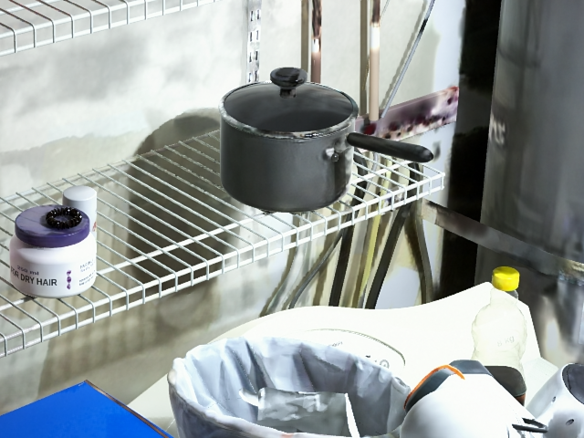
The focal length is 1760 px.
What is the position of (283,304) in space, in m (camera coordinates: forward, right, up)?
(2.866, -0.014, -0.139)

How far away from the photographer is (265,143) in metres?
2.31

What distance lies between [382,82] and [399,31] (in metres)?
0.09

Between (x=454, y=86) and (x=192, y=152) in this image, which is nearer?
(x=192, y=152)

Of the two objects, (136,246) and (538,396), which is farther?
(136,246)

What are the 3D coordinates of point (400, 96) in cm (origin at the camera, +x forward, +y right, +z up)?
(287.6, 17.7, 20.1)

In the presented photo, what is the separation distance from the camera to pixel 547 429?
1658mm

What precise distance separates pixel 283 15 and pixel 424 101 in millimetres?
378

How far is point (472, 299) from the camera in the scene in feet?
8.79

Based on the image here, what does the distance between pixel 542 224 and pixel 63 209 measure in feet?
2.98

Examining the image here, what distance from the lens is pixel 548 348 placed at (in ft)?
9.26

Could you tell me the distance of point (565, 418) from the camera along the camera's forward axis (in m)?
1.87

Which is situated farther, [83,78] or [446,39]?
[446,39]

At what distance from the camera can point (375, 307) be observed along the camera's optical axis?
9.959 feet

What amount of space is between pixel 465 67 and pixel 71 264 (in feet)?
3.49

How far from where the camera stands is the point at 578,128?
2.66m

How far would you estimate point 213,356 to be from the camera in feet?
7.05
